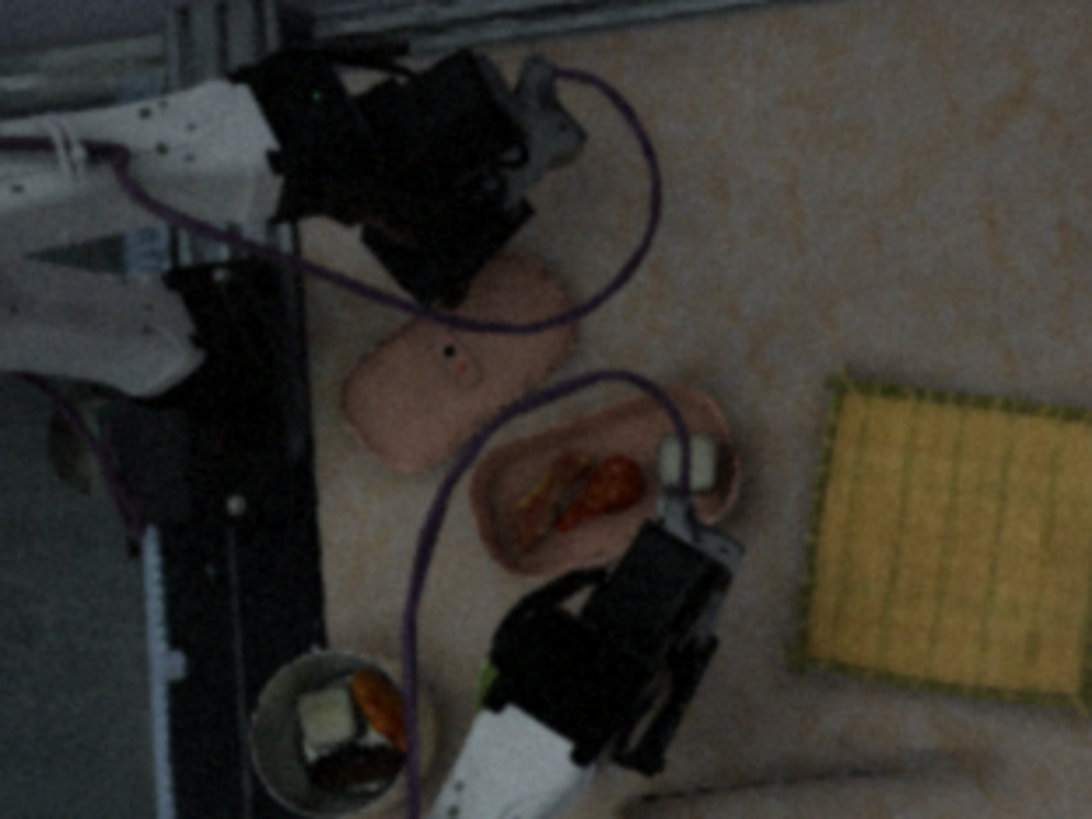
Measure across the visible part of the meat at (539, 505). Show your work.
True span: about 7.9 cm
Edges: (514, 539), (580, 451)
Span in the image = sqrt((580 - 514)^2 + (539 - 451)^2) = 110 px
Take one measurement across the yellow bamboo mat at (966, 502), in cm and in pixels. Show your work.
True span: about 21.3 cm
Edges: (942, 692), (980, 396)
Span in the image = sqrt((980 - 942)^2 + (692 - 396)^2) = 298 px
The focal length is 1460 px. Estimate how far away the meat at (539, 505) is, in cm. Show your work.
Distance from the camera = focal length * true span / span in the image = 1460 * 7.9 / 110 = 104.9 cm
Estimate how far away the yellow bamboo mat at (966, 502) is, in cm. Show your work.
Distance from the camera = focal length * true span / span in the image = 1460 * 21.3 / 298 = 104.4 cm
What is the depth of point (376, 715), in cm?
102.7
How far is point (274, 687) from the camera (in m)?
1.01
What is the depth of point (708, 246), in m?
1.08
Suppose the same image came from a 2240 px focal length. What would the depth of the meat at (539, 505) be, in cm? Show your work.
Distance from the camera = focal length * true span / span in the image = 2240 * 7.9 / 110 = 160.9 cm
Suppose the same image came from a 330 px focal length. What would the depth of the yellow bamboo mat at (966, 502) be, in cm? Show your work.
Distance from the camera = focal length * true span / span in the image = 330 * 21.3 / 298 = 23.6 cm
